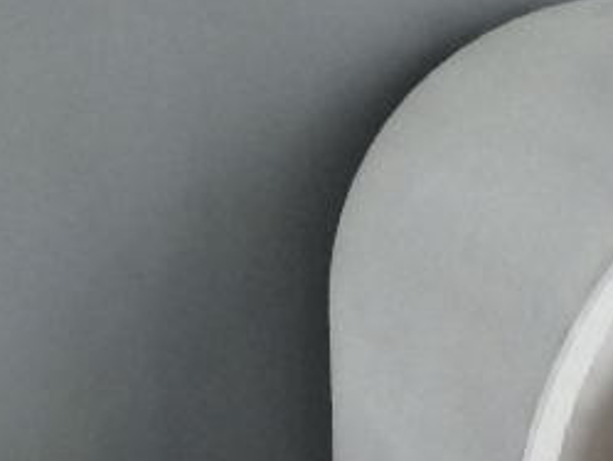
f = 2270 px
(1) Please identify which of the spot at pixel (40, 277) and the spot at pixel (562, 198) is nearest the camera.
Solution: the spot at pixel (562, 198)
(2) The spot at pixel (131, 454) or the spot at pixel (508, 378), farther from camera?
Solution: the spot at pixel (131, 454)
(3) For this image, determine the depth of the spot at pixel (109, 112). Report lengths in mm.
Solution: 276 millimeters
(4) Camera distance of the spot at pixel (304, 420)? Report lengths in mm.
Solution: 294 millimeters
(5) Checking: how far is the spot at pixel (55, 262) from my camera right now? Report lengths in mm.
Solution: 279 millimeters
(6) how far away is the spot at pixel (40, 277) from the spot at pixel (109, 112)
Report lengths in mm.
Solution: 22 millimeters
